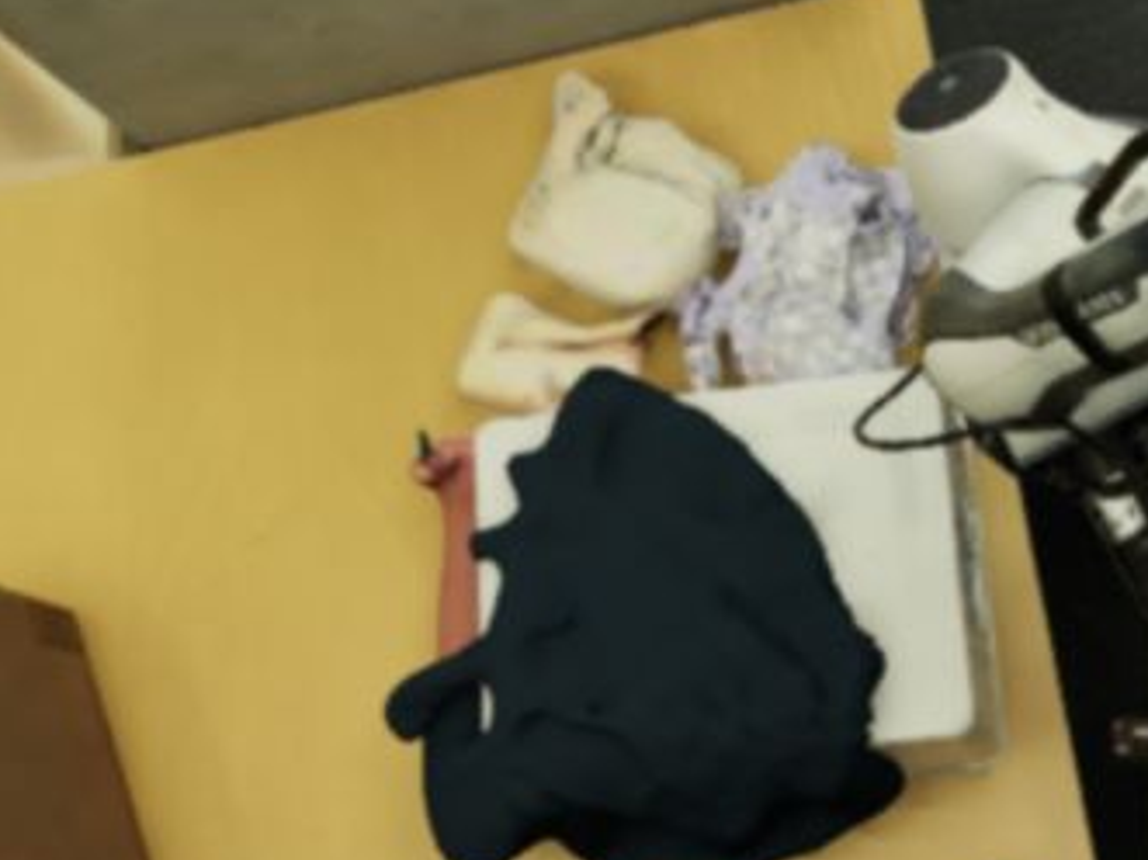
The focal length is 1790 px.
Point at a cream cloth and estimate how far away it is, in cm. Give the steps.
Position in the image: (653, 206)
Edge pixels: (544, 163), (717, 256)
Size in the image = √((717 - 544)² + (256 - 163)²) = 196 px
Physical size ≈ 17.1 cm
Depth = focal length · physical size / size in the image = 1790 · 17.1 / 196 = 156.2 cm
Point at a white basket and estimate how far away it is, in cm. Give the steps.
Position in the image: (900, 566)
Edge pixels: (802, 381), (1002, 742)
Size in the image = √((1002 - 802)² + (742 - 381)²) = 413 px
Physical size ≈ 32.1 cm
Depth = focal length · physical size / size in the image = 1790 · 32.1 / 413 = 139.1 cm
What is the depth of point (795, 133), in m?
1.583
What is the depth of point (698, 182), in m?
1.526
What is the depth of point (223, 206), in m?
1.700
